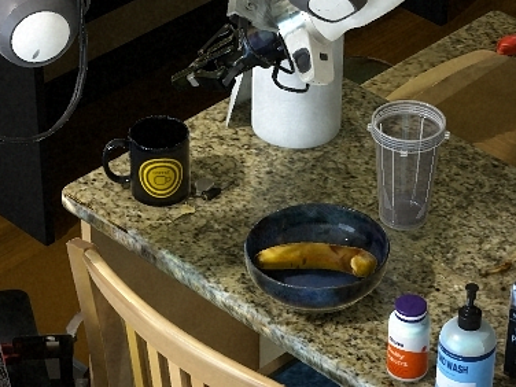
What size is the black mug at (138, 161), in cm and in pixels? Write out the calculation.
True size ≈ 12.1 cm
Edges: (103, 161), (190, 161)
Size in the image = 190 − 103 = 87 px
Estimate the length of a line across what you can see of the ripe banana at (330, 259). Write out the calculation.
True size ≈ 15.6 cm
Edges: (258, 253), (377, 263)
Size in the image = √((377 − 258)² + (263 − 253)²) = 119 px
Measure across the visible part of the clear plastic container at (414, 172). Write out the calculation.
True size ≈ 17.4 cm
Edges: (405, 100), (421, 226)
Size in the image = √((421 − 405)² + (226 − 100)²) = 127 px
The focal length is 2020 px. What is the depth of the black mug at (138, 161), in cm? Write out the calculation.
Depth = focal length × true size ÷ size in the image = 2020 × 12.1 ÷ 87 = 280.9 cm
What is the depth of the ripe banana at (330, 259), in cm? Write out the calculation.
Depth = focal length × true size ÷ size in the image = 2020 × 15.6 ÷ 119 = 264.8 cm
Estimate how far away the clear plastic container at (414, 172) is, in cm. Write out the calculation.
Depth = focal length × true size ÷ size in the image = 2020 × 17.4 ÷ 127 = 276.8 cm
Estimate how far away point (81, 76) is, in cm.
231.8
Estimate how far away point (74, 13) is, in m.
2.29
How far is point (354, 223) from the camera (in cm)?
267.7
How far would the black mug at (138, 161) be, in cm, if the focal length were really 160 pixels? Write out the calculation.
Depth = focal length × true size ÷ size in the image = 160 × 12.1 ÷ 87 = 22.3 cm
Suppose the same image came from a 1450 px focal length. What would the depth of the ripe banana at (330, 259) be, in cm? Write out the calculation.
Depth = focal length × true size ÷ size in the image = 1450 × 15.6 ÷ 119 = 190.1 cm
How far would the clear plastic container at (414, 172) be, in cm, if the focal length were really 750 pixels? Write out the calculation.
Depth = focal length × true size ÷ size in the image = 750 × 17.4 ÷ 127 = 102.8 cm
